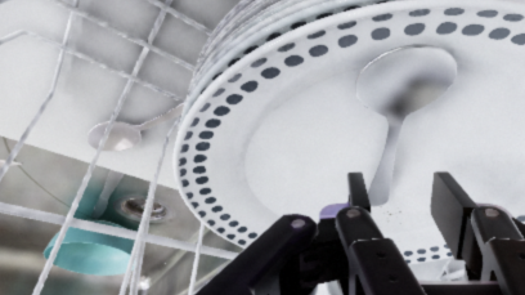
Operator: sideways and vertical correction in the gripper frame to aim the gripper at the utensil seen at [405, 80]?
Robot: right by 0.5 cm; up by 4.7 cm
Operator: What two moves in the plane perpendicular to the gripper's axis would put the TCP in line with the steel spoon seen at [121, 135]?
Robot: left by 21.7 cm; down by 2.2 cm
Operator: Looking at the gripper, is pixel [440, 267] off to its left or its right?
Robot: right
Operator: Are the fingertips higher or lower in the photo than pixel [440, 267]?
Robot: higher
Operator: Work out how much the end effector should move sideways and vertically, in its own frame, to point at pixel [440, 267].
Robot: right by 8.1 cm; down by 16.0 cm
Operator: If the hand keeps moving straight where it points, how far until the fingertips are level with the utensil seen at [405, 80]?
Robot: 2.4 cm
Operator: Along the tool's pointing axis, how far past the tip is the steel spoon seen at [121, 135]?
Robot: 14.5 cm
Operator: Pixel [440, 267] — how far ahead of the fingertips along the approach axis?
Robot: 15.8 cm
